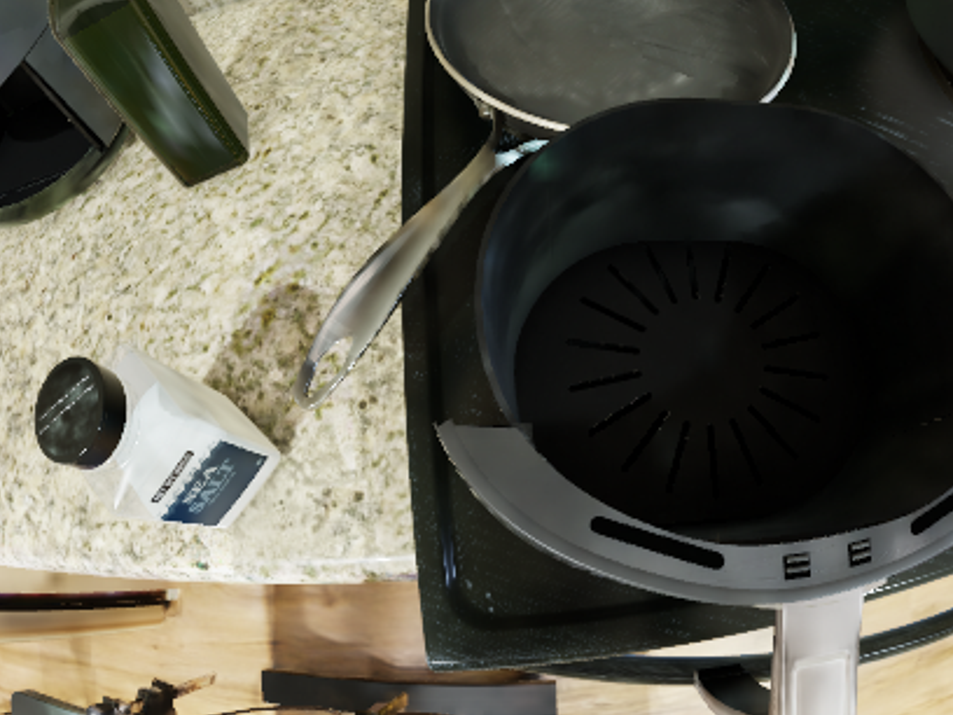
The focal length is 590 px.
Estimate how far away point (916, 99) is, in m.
0.416
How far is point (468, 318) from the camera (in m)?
0.358
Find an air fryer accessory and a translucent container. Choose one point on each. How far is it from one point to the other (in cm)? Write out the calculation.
Air fryer accessory: at (718, 365), depth ≈ 31.2 cm
Translucent container: at (199, 433), depth ≈ 27.9 cm
Offset in the image plane ≈ 28.1 cm
Depth offset = 31.2 − 27.9 = 3.3 cm
Distance = √(offset in the image plane² + depth offset²) = √(28.1² + 3.3²) = 28.3 cm
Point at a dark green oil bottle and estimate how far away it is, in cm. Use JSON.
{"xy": [148, 33], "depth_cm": 29.6}
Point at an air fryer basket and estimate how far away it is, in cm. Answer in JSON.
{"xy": [781, 195], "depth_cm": 28.3}
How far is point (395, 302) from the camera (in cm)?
26.3
